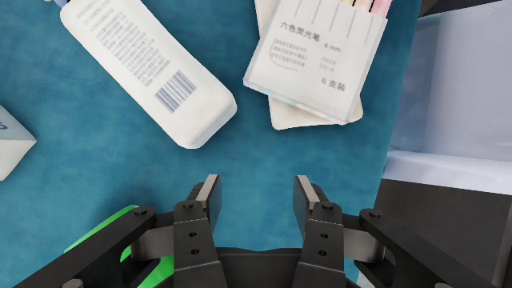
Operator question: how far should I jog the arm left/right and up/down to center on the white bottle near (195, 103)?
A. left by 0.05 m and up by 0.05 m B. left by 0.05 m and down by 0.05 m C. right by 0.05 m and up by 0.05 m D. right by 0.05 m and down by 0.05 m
A. left by 0.05 m and up by 0.05 m
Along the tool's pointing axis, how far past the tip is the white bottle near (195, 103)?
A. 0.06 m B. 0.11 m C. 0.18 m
A. 0.06 m
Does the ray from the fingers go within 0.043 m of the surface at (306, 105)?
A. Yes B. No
B. No
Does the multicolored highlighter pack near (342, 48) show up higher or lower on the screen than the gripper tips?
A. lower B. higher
B. higher
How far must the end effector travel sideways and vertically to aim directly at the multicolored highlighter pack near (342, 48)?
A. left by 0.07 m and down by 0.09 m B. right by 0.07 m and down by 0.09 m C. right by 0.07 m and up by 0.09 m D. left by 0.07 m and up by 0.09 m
C. right by 0.07 m and up by 0.09 m
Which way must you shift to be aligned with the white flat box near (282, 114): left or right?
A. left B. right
B. right
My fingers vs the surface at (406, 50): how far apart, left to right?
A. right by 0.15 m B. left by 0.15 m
A. right by 0.15 m
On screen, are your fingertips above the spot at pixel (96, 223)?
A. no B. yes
B. yes
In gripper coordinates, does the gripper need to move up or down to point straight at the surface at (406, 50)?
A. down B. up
B. up
